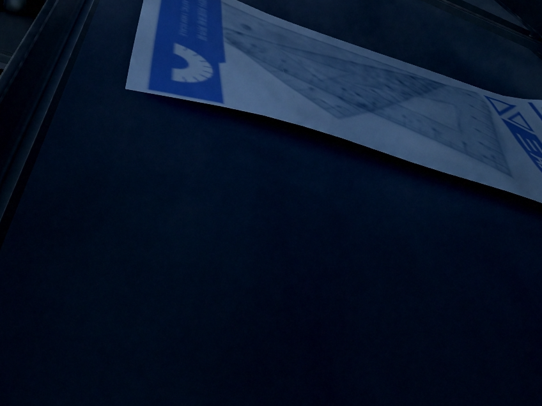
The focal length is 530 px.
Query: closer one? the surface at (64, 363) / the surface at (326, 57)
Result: Going with the surface at (64, 363).
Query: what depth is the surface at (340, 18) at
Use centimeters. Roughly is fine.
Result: Around 23 centimeters.
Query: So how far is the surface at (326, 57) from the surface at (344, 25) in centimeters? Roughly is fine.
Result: I'd say 6 centimeters.
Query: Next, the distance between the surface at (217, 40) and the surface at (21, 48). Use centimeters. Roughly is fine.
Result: Best guess: 5 centimeters.
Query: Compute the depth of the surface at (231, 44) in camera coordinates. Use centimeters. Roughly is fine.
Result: I'd say 15 centimeters.
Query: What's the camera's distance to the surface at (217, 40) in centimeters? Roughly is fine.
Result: Somewhere near 15 centimeters.
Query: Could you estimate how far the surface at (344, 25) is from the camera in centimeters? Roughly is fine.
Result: Looks like 22 centimeters.
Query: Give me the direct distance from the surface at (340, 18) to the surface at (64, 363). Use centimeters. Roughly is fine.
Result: It comes to 20 centimeters.
